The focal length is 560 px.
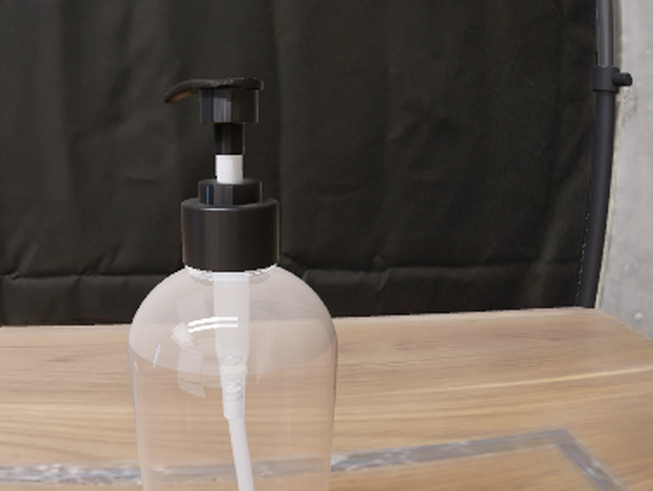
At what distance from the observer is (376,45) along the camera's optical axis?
52.9 cm

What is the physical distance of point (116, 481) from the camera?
0.282m

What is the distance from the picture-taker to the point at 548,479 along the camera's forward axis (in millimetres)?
300

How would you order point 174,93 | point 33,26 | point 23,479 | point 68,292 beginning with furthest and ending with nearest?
point 68,292 > point 33,26 > point 23,479 > point 174,93

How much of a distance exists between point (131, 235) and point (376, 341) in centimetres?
25.7

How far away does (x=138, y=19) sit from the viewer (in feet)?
1.577

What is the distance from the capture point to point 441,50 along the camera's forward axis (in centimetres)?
54.1

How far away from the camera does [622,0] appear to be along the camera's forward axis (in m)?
0.567

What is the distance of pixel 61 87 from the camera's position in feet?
1.575

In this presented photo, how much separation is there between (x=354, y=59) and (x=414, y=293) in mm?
253

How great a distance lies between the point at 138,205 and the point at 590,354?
1.508 feet

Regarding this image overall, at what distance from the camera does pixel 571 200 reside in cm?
62.8

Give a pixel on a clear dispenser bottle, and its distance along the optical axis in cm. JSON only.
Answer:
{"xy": [217, 431], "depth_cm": 14.9}

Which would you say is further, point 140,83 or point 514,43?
point 514,43

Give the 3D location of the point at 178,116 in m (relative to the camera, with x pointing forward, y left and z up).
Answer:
(0.504, 0.138, 0.124)

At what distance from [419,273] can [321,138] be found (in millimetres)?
177

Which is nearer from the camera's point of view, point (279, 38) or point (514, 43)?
point (279, 38)

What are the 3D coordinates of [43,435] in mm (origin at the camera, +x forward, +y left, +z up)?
(320, 187, -125)
